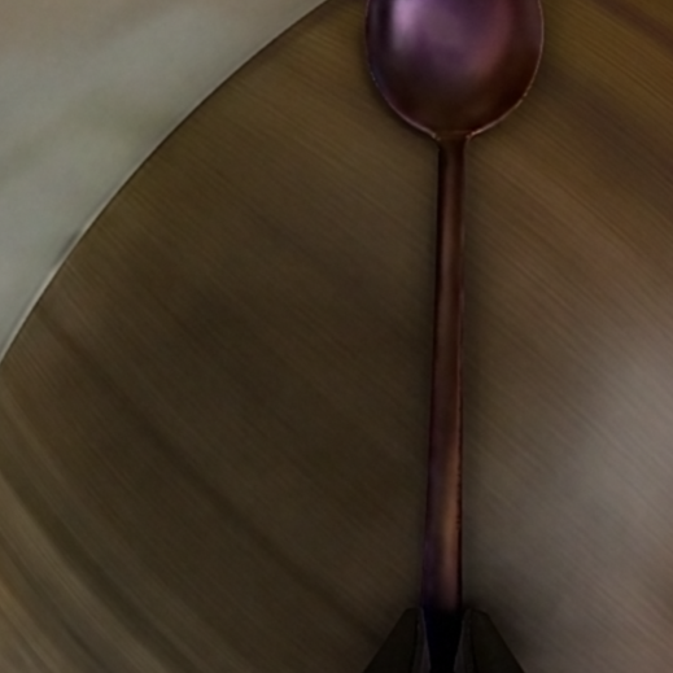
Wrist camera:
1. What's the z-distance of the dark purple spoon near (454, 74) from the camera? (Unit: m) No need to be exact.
approximately 0.10 m
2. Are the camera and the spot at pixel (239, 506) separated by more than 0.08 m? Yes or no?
yes
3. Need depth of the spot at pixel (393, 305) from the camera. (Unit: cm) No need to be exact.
approximately 10 cm
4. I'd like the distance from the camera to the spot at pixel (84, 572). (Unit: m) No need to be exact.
approximately 0.11 m
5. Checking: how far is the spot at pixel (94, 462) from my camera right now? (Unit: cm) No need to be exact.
approximately 11 cm
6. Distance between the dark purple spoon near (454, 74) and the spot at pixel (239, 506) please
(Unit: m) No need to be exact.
approximately 0.10 m
